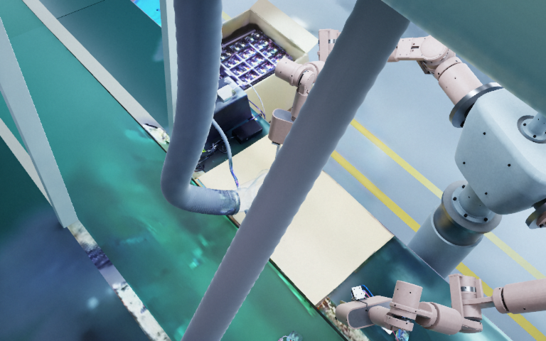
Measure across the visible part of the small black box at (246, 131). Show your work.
Physical size ≈ 10.8 cm
Opposite edges: (235, 138), (259, 124)
Size in pixels = √((259 - 235)² + (138 - 124)²) = 28 px
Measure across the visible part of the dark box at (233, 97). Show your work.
Physical size ≈ 18.5 cm
Opposite edges: (226, 76), (241, 122)
Size in pixels = √((241 - 226)² + (122 - 76)²) = 48 px
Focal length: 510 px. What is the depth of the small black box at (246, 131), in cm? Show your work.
Depth = focal length · physical size / size in pixels = 510 · 10.8 / 28 = 196.7 cm
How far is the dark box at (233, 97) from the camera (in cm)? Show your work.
Depth = focal length · physical size / size in pixels = 510 · 18.5 / 48 = 196.6 cm
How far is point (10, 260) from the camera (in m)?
1.536
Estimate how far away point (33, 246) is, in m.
1.570
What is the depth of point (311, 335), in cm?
151.8
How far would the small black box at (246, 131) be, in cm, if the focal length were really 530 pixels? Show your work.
Depth = focal length · physical size / size in pixels = 530 · 10.8 / 28 = 204.4 cm
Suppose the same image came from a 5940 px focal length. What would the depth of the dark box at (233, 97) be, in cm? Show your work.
Depth = focal length · physical size / size in pixels = 5940 · 18.5 / 48 = 2289.4 cm
